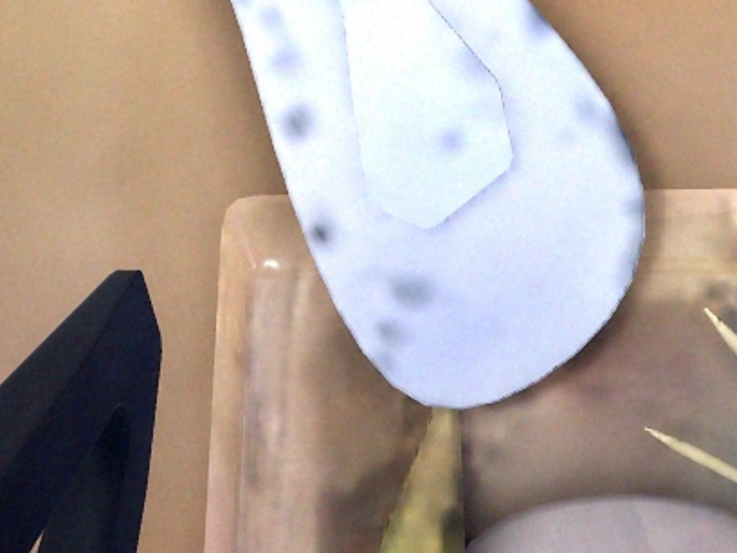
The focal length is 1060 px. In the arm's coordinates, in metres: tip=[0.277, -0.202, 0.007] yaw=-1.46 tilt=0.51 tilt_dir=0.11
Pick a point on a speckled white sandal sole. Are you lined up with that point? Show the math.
Speckled white sandal sole: at (393, 191)
Where the gripper would land: (468, 224)
Gap right in the image ≈ -0.010 m
Gap up in the image ≈ 0.005 m
Image right, in the arm's axes = (cos(yaw), sin(yaw)) = (cos(-1.46), sin(-1.46)) = (0.111, -0.994)
Image up, in the arm's axes = (-sin(yaw), cos(yaw)) = (0.994, 0.111)
Move = gap right × image right + gap up × image up = -0.010 × (0.111, -0.994) + 0.005 × (0.994, 0.111) = (0.004, 0.010) m
Goal = tip + move = (0.277, -0.202) + (0.004, 0.010) = (0.281, -0.192) m
Distance to move = √(0.004² + 0.010²) = 0.011 m
Lined up (within 0.02 m)? 0.011 < 0.02, so yes
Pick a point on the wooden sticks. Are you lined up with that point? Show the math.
Wooden sticks: at (674, 444)
Where the gripper would land: (468, 224)
Gap right in the image ≈ 0.032 m
Gap up in the image ≈ -0.037 m
Image right, in the arm's axes = (cos(yaw), sin(yaw)) = (cos(-1.46), sin(-1.46)) = (0.111, -0.994)
Image up, in the arm's axes = (-sin(yaw), cos(yaw)) = (0.994, 0.111)
Move = gap right × image right + gap up × image up = 0.032 × (0.111, -0.994) + (-0.037) × (0.994, 0.111) = (-0.033, -0.036) m
Goal = tip + move = (0.277, -0.202) + (-0.033, -0.036) = (0.244, -0.238) m
Distance to move = √((-0.033)² + (-0.036)²) = 0.049 m
Lined up (within 0.02 m)? 0.049 ≥ 0.02, so no
